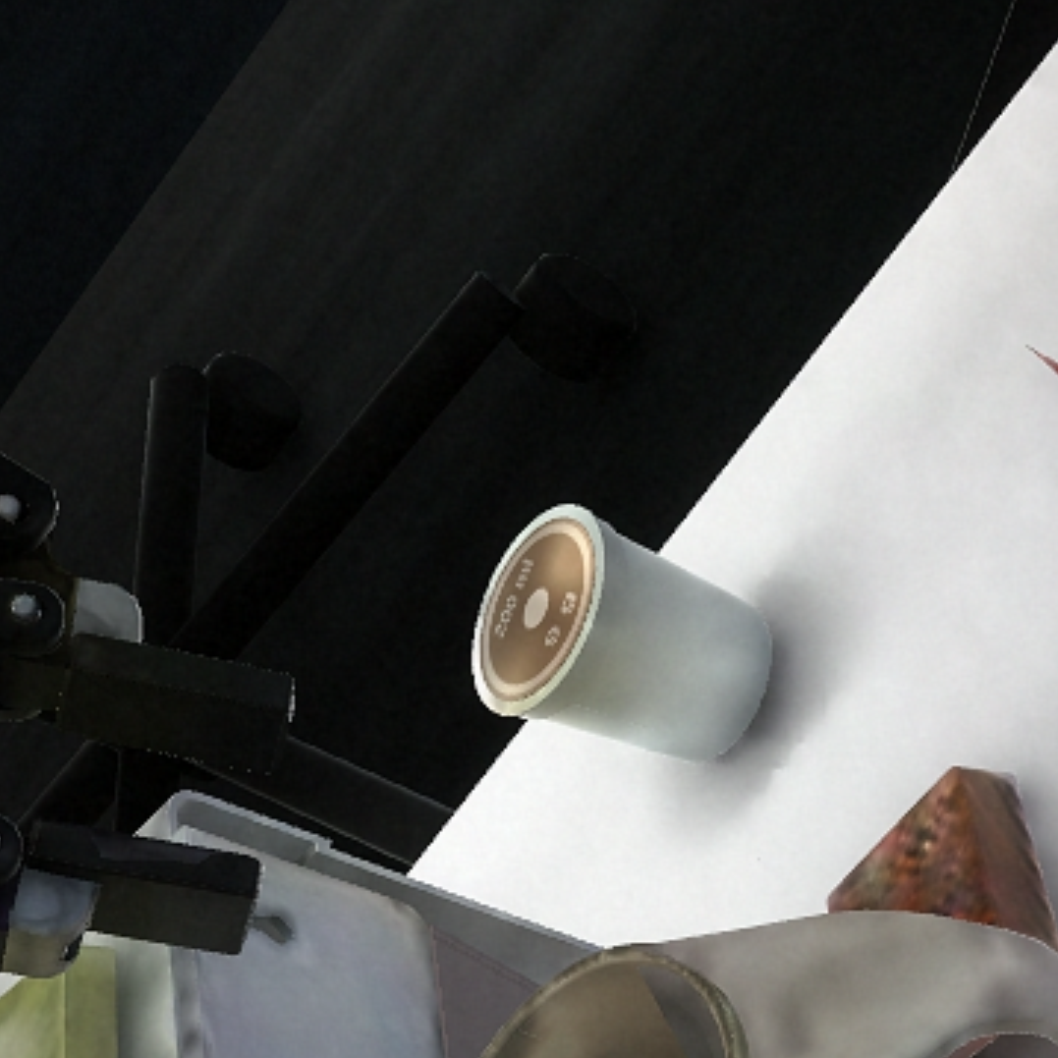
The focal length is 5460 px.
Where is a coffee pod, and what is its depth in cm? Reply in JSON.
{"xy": [537, 638], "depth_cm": 105.2}
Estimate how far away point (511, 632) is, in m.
1.061
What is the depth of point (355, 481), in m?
2.680
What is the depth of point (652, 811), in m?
1.086
